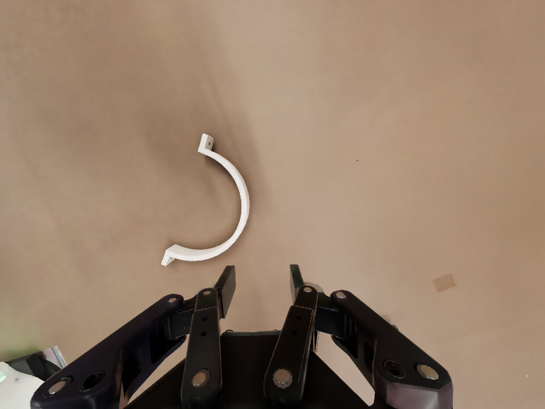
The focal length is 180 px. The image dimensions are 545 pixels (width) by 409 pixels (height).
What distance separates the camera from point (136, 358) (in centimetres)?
8.5

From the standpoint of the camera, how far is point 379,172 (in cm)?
26.0

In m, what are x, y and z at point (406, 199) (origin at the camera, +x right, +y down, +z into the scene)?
(0.196, -0.007, 0.264)

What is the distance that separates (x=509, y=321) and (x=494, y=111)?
0.320m

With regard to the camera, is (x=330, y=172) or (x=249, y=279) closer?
(x=330, y=172)

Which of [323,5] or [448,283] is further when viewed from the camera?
[448,283]

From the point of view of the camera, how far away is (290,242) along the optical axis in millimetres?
277

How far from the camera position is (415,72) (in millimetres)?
242

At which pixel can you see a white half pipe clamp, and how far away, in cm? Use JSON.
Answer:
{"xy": [175, 253], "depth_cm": 25.8}

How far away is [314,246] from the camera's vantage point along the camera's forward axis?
27.7 cm

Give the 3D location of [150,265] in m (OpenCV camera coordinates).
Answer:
(-0.194, 0.096, 0.287)

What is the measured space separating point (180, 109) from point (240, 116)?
8.6 cm

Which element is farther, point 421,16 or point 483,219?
point 483,219

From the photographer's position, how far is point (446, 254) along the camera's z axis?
0.273 metres

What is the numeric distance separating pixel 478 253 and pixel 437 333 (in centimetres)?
14.2

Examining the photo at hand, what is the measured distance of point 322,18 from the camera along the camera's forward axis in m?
0.236

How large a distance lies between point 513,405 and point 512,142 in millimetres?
432

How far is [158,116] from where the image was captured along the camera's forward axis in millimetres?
257
